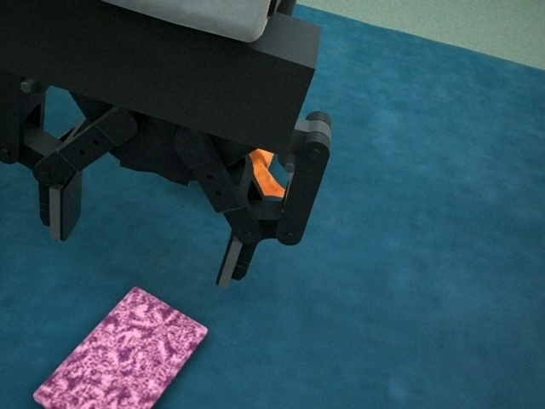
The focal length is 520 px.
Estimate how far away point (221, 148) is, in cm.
21.4
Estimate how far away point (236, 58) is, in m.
0.116
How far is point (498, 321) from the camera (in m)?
0.374
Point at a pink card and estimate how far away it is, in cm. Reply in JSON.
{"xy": [109, 374], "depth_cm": 29.5}
